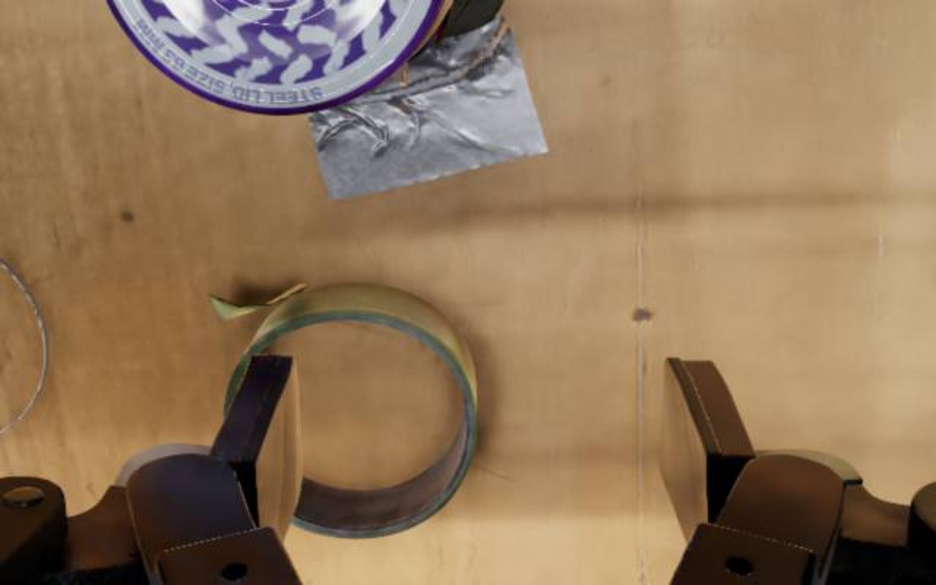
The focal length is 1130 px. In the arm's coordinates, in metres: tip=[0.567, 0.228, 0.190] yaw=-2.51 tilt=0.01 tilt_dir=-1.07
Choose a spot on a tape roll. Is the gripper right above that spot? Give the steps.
Tape roll: at (392, 306)
Spot straight below the gripper: (476, 152)
Error right in the picture ≈ -0.026 m
Error up in the picture ≈ -0.046 m
Picture right, in the arm's axes = (cos(yaw), sin(yaw)) = (cos(-2.51), sin(-2.51)) = (-0.807, -0.590)
Picture up, in the arm's axes = (-sin(yaw), cos(yaw)) = (0.590, -0.807)
Move = error right * picture right + error up * picture up = -0.026 * (-0.807, -0.590) + (-0.046) * (0.590, -0.807) = (-0.006, 0.052) m
New position = tip + move = (0.567, 0.228) + (-0.006, 0.052) = (0.561, 0.280) m
Length of the move = sqrt((-0.006)^2 + 0.052^2) = 0.052 m
Lined up (within 0.02 m)? 0.052 >= 0.02, so no
